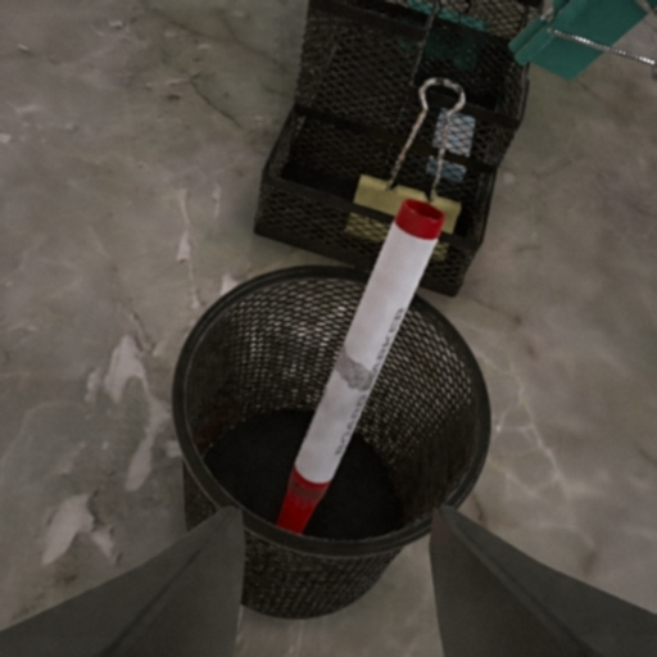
In camera coordinates, the teal binder clip seen at x=588, y=22 has a depth of 22.1 centimeters.
The z-distance from the camera to the black mesh pen cup seen at x=350, y=547 is 18.0 centimeters.
Weighing the white marker seen at x=341, y=393 against the black mesh desk organizer seen at x=316, y=173 for camera distance, the nearer is the white marker.
From the viewpoint of this photo, point x=137, y=0 is 43.6 centimeters away.
Given point x=186, y=67 and point x=76, y=297, the farther one from the lens is point x=186, y=67.
